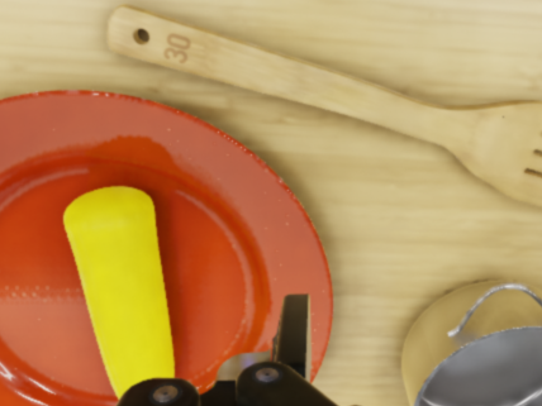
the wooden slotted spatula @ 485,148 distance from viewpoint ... 30.9 cm
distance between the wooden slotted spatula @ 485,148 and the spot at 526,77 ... 4.4 cm
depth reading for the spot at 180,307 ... 36.3 cm
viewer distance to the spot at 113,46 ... 29.1 cm
